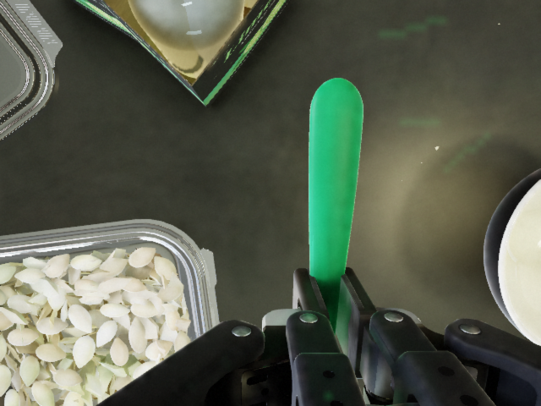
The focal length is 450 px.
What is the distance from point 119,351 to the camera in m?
0.257

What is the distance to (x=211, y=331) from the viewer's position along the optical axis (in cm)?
11.4

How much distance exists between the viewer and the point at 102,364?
25.8 cm

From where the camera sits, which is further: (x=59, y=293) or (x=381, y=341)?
(x=59, y=293)

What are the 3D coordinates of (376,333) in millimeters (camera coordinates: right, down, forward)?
(28, 34, 118)

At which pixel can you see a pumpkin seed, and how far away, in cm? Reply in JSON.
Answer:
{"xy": [17, 303], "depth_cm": 24.6}

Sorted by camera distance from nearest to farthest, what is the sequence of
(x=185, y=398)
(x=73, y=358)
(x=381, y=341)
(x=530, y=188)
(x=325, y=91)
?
(x=185, y=398) → (x=381, y=341) → (x=325, y=91) → (x=530, y=188) → (x=73, y=358)

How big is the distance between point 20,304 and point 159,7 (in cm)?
17.8

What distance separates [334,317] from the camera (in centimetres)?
15.9

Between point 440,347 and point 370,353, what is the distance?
0.060 feet

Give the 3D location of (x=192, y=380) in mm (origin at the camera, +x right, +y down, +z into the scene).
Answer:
(-16, 37, 95)

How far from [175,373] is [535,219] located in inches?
11.11

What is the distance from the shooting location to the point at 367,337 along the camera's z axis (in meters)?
0.127

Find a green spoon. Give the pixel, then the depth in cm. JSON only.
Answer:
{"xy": [325, 205], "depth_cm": 14.9}

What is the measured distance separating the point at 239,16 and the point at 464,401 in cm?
16.0

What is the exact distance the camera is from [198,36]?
176 millimetres

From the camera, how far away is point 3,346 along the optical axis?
24.9cm

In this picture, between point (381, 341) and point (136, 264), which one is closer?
point (381, 341)

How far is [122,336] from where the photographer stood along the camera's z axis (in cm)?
26.5
